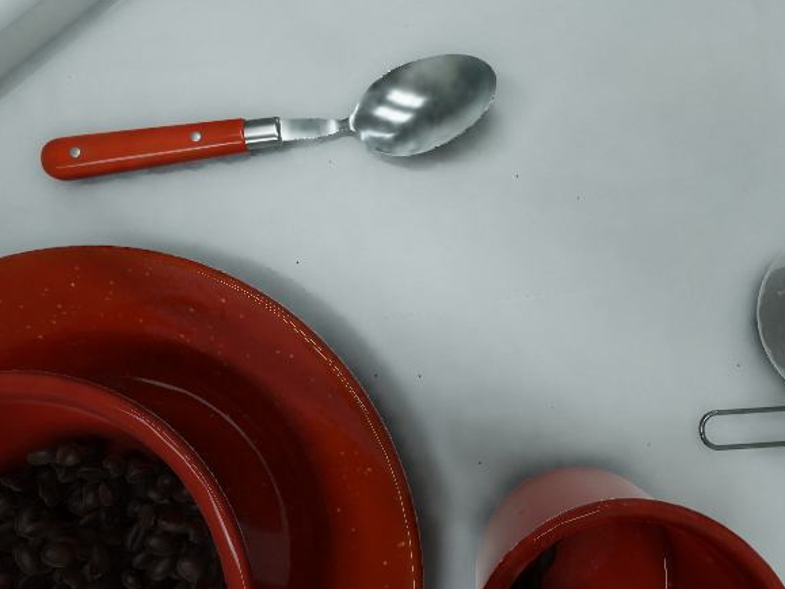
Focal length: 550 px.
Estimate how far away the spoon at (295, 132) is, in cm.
23.2
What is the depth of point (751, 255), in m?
0.234
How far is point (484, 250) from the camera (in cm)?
23.4
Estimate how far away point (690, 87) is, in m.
0.243
